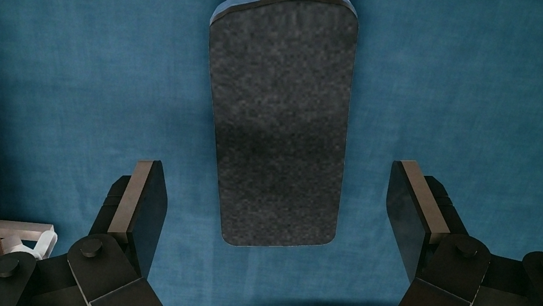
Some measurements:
- sideways offset of point (244, 209) from fingertips: left: 0.014m
- side shift to align with the dark eraser: right: 0.005m
- point (257, 13) left-right offset relative to the gripper: left: 0.007m
- fingers to the dark eraser forward along the gripper's axis: 0.028m
- point (210, 42) offset left or right of the gripper: left: 0.024m
